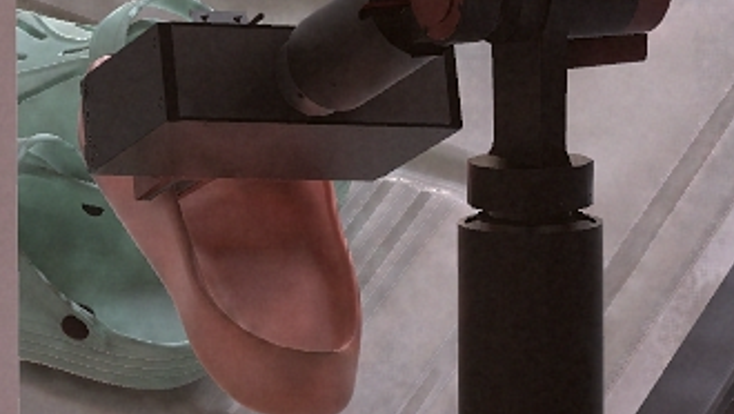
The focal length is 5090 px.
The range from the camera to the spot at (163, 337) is 2.44 m.
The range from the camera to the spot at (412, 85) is 2.19 m.
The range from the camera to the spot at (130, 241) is 2.48 m.
